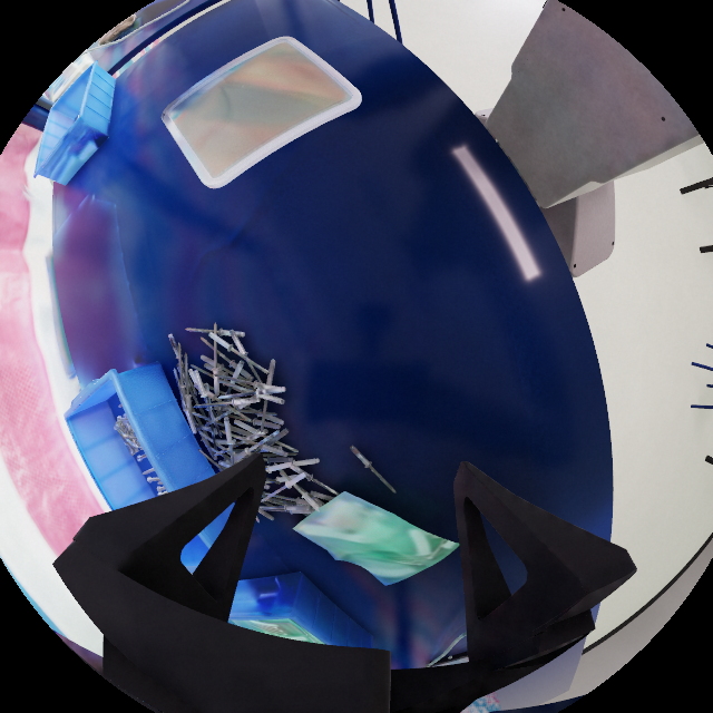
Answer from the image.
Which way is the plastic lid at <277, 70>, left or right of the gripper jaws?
left
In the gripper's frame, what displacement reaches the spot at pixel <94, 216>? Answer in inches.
left by 10.1 in, up by 5.8 in, forward by 3.8 in
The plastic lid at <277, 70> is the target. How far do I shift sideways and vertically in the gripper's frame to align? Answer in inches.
left by 2.8 in, up by 9.7 in
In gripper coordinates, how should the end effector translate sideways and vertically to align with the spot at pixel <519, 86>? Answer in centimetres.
right by 18.1 cm, up by 32.0 cm
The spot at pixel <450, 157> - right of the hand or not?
yes
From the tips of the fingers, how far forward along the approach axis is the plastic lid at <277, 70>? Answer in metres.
around 0.121 m
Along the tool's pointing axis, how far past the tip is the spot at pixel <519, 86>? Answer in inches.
around 8.6 in
